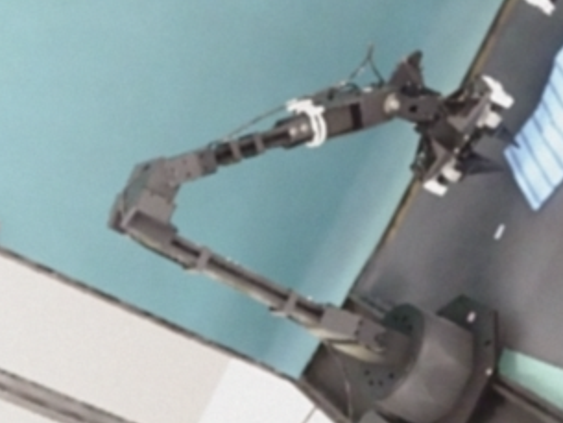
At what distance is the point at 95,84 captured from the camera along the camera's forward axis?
66.61 inches

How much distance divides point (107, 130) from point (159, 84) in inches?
3.80

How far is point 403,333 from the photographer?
143.5cm

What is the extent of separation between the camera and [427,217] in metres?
1.75

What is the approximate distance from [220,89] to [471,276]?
45.2 centimetres

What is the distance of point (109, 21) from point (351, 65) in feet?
1.18

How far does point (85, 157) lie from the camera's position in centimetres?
170.4

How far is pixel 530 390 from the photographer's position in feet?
4.35

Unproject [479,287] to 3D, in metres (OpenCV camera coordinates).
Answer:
(0.249, 0.096, 1.544)

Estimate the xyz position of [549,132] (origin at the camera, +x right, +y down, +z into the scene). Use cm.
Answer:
(33.3, -9.9, 152.9)

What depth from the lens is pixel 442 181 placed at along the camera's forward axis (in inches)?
60.91

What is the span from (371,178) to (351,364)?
11.07 inches

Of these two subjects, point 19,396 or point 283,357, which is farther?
point 283,357

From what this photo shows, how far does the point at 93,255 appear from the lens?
1.73 metres

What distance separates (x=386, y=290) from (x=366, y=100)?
1.304ft

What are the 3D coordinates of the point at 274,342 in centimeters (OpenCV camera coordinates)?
(-1.1, 19.6, 183.4)

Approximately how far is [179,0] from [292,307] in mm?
542

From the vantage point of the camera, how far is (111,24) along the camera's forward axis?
1686 mm

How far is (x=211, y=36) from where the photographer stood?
173.1cm
